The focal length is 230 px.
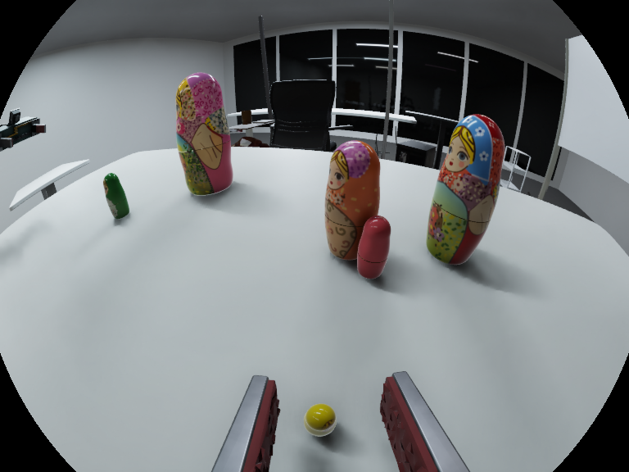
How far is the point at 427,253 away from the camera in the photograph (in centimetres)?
19.3

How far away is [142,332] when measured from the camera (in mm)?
118

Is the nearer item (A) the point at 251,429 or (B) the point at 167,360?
(A) the point at 251,429

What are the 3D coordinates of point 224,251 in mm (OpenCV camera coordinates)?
(-80, 14, 195)

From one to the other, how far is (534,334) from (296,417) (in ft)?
0.58

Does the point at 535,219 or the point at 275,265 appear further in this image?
the point at 535,219

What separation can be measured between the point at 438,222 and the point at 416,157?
1.51 meters

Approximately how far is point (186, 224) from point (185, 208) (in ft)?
0.15

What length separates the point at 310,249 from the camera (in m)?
0.20

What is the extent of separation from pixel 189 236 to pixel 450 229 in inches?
9.49

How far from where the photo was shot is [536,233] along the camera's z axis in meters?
0.22

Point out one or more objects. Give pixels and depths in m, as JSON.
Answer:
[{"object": "large pink doll", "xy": [212, 167], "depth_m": 0.278}, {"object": "orange doll", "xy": [361, 180], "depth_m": 0.145}, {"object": "green doll", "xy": [111, 187], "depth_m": 0.223}, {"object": "office chair", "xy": [309, 129], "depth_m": 1.446}, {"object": "tiny pink doll", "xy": [364, 270], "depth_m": 0.164}]

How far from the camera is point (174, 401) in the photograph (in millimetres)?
85

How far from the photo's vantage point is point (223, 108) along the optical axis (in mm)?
262

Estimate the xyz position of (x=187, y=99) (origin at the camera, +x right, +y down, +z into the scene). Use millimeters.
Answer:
(-156, -168, 221)

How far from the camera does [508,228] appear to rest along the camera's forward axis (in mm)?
233

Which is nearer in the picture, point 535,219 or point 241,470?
point 241,470

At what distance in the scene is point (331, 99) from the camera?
1224 mm
